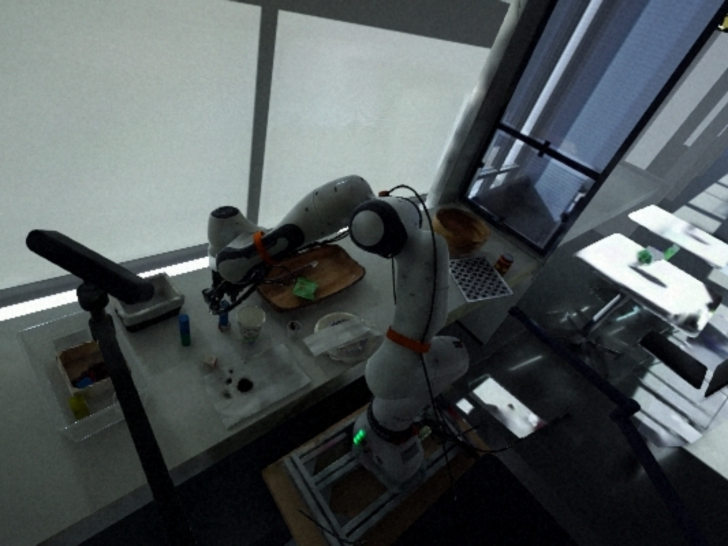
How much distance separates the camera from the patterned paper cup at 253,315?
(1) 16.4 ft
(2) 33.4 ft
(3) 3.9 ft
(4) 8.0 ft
3
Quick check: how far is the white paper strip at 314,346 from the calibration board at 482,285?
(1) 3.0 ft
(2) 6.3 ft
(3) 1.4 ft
1
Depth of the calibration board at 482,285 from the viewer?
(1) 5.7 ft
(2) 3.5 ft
1
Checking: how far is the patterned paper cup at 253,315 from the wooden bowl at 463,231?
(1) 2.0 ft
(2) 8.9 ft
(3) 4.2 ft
3
